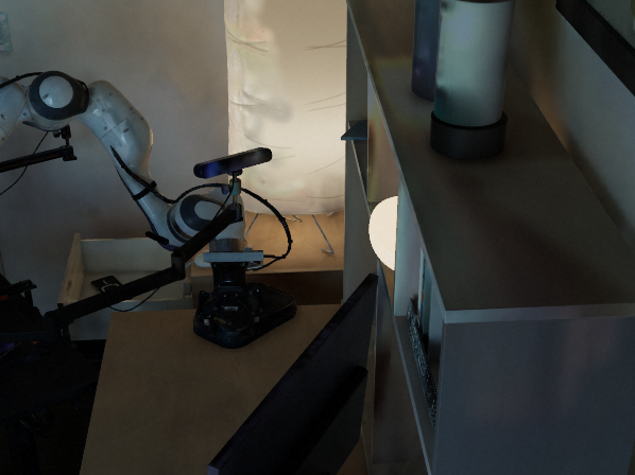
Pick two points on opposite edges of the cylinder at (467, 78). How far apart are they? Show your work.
Physical span ≈ 9.4 cm
Edge pixels: (435, 76), (505, 81)
Span in pixels = √((505 − 435)² + (81 − 76)²) = 70 px
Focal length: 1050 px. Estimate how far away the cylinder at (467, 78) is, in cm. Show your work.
Depth = focal length × physical span ÷ span in pixels = 1050 × 9.4 ÷ 70 = 141.0 cm
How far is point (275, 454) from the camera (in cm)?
150.1
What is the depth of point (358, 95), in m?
2.238
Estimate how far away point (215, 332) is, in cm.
237.4
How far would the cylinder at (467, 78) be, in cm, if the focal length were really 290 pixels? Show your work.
Depth = focal length × physical span ÷ span in pixels = 290 × 9.4 ÷ 70 = 38.9 cm
